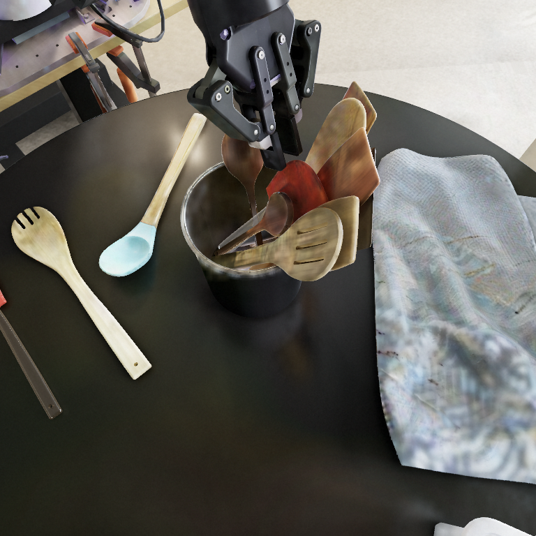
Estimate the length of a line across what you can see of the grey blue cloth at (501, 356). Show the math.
Real span ≈ 42.6 cm
Edges: (494, 158), (506, 480)
Span in pixels = √((506 − 494)² + (480 − 158)²) = 322 px
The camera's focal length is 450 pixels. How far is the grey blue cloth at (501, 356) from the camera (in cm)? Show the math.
Depth = focal length × real span ÷ span in pixels = 450 × 42.6 ÷ 322 = 59.5 cm
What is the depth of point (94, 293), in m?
0.598
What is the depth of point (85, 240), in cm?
63.0
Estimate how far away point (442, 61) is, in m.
1.818
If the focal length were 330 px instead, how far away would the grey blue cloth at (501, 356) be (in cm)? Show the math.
Depth = focal length × real span ÷ span in pixels = 330 × 42.6 ÷ 322 = 43.7 cm
